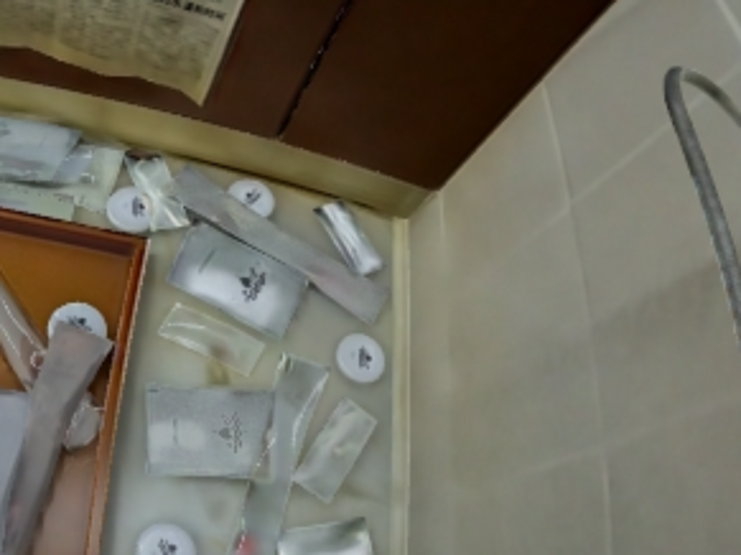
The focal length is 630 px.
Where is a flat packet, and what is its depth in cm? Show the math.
Pixel: (222, 434)
Opposite edges: (147, 428), (261, 433)
Span in pixels = sqrt((261 - 147)**2 + (433 - 428)**2) = 114 px
Actual span ~ 8.3 cm
Depth = focal length * actual span / span in pixels = 630 * 8.3 / 114 = 45.9 cm
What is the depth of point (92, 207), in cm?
48.4
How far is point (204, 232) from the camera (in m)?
0.509
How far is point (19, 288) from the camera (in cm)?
43.4
